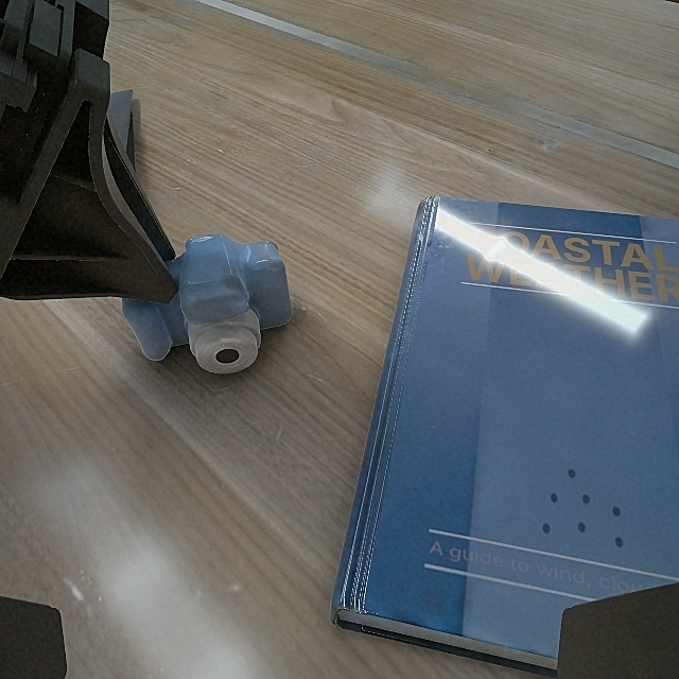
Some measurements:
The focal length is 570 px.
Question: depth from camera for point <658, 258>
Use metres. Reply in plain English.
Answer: The camera sees point <658, 258> at a depth of 0.304 m.

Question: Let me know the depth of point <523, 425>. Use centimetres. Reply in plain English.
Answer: Point <523, 425> has a depth from the camera of 24.4 cm.

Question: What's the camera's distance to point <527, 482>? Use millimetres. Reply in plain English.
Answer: The distance from the camera to point <527, 482> is 227 mm.

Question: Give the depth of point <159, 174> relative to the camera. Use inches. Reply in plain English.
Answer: The distance between the lens and point <159, 174> is 16.5 in.

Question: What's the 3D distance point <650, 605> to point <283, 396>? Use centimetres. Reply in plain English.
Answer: distance from point <650, 605> to point <283, 396> is roughly 23.5 cm

